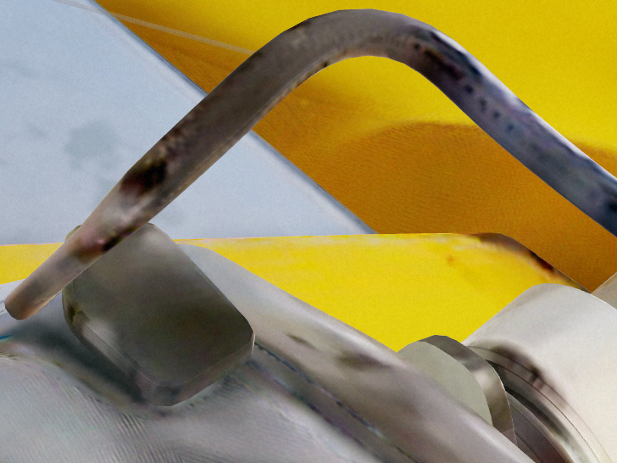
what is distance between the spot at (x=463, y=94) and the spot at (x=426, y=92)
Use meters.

0.460

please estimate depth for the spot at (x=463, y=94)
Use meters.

0.227

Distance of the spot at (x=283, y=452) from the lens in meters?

0.228

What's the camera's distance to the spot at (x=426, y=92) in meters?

0.686

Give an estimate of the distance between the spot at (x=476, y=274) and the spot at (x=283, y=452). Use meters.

0.288

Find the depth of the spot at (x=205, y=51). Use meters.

0.708

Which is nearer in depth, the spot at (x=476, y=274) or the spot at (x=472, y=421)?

spot at (x=472, y=421)

